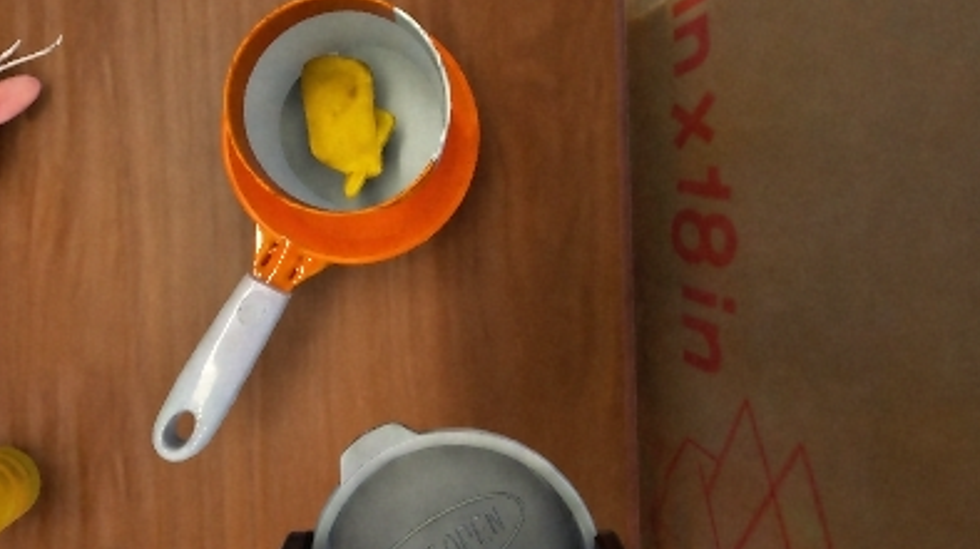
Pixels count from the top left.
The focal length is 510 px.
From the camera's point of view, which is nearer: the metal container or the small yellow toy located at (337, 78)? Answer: The metal container
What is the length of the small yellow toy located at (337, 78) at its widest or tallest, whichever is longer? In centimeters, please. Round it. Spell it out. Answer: Four centimetres
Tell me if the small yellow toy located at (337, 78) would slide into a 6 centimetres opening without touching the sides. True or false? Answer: True
